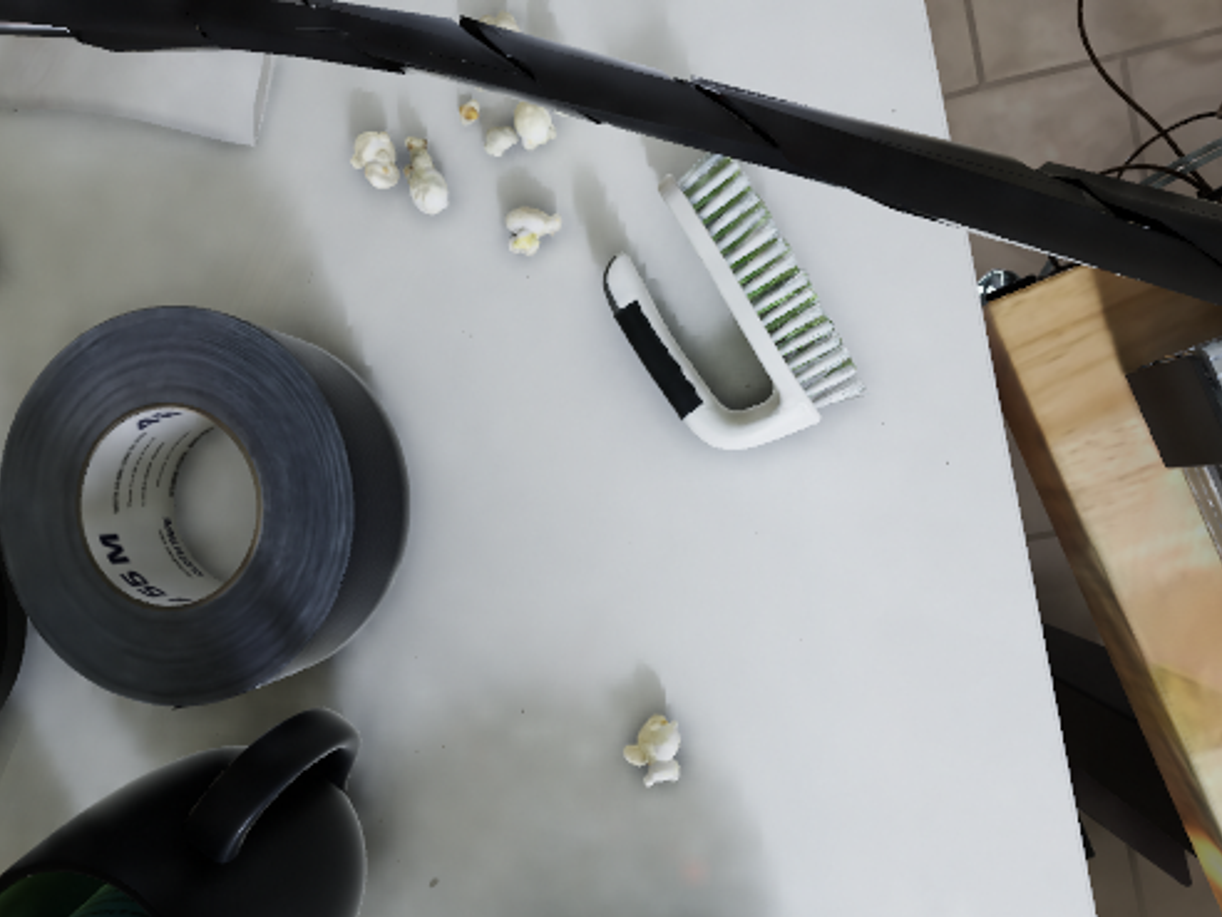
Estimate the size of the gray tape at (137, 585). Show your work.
Actual span ≈ 16.1 cm
Opposite edges: (5, 448), (394, 578)
Span in pixels = √((394 − 5)² + (578 − 448)²) = 410 px
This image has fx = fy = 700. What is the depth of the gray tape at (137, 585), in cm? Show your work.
Distance = focal length × actual span / span in pixels = 700 × 16.1 / 410 = 27.5 cm
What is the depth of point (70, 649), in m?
0.27
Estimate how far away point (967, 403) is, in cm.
26.8
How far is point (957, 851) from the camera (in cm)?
26.9
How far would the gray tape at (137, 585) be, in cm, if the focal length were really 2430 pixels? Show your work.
Distance = focal length × actual span / span in pixels = 2430 × 16.1 / 410 = 95.4 cm
